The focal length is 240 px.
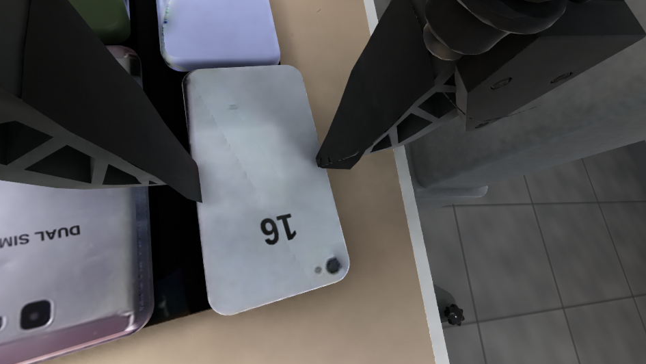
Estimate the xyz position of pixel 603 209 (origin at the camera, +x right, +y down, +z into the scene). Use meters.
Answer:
(1.459, 0.144, 1.267)

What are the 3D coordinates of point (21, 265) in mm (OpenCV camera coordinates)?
(-117, 32, 92)

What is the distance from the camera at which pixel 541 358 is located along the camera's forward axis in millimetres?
958

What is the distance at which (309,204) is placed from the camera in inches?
4.34

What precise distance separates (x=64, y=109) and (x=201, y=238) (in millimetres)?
70

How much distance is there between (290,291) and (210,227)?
0.137 ft

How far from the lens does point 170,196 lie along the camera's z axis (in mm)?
119

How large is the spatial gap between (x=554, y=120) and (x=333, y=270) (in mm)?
166

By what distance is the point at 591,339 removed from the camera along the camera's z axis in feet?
3.403

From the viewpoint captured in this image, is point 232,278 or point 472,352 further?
point 472,352

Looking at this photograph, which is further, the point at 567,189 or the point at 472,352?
the point at 567,189

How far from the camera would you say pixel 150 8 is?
0.144 metres

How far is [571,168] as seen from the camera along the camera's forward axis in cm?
129.4

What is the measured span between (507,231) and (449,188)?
3.469 feet

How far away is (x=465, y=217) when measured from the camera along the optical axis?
105.2cm

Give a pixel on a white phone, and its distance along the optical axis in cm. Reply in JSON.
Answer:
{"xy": [285, 227], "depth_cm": 10.5}

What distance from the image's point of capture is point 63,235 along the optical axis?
9.8 centimetres
